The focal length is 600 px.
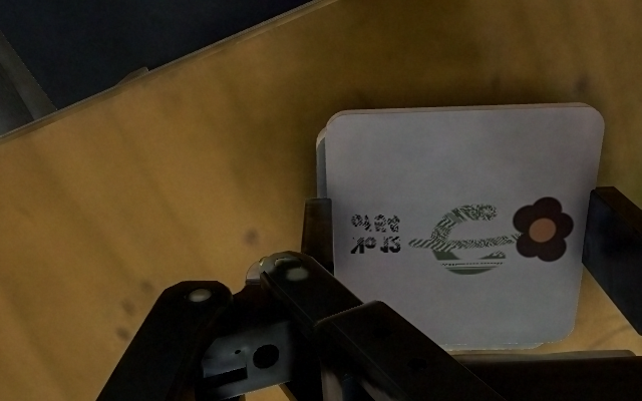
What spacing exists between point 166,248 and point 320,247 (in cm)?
7.1

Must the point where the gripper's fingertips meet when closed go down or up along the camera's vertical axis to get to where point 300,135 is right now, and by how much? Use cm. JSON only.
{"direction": "up", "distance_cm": 2.3}

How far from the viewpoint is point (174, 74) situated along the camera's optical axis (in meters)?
0.166

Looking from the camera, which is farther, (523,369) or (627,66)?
(627,66)

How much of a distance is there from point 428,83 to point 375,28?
0.84 inches

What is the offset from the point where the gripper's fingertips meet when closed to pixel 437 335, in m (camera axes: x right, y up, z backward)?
(-0.002, -0.035, -0.005)

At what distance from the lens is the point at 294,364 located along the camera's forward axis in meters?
0.119

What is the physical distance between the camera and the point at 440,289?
0.168m

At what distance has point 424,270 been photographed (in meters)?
0.165

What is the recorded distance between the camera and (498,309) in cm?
17.0

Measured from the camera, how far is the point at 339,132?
150mm

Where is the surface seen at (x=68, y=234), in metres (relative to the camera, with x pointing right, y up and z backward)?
(-0.077, -0.010, -0.184)

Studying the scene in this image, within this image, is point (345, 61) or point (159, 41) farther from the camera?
point (159, 41)

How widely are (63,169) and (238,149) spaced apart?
0.052 metres

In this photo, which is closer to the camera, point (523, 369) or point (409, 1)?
point (523, 369)

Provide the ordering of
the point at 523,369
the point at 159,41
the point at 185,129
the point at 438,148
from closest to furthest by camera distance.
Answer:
the point at 523,369
the point at 438,148
the point at 185,129
the point at 159,41

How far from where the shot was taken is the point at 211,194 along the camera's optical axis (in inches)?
7.05

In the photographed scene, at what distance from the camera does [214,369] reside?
0.114 m

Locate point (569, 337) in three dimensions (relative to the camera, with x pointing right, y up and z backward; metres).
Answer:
(0.081, -0.045, -0.197)

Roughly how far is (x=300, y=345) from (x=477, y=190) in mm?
66

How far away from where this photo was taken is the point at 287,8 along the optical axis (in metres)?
0.671

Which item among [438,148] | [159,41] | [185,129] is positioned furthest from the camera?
[159,41]

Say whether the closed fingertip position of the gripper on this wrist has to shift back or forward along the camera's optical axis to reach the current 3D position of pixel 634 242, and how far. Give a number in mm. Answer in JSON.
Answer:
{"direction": "back", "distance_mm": 36}

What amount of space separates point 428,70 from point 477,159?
0.101ft

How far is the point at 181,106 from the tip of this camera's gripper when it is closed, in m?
0.081

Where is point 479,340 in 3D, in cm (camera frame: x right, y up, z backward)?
(4.6, -4.0, -17.4)

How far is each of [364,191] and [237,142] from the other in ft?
0.137
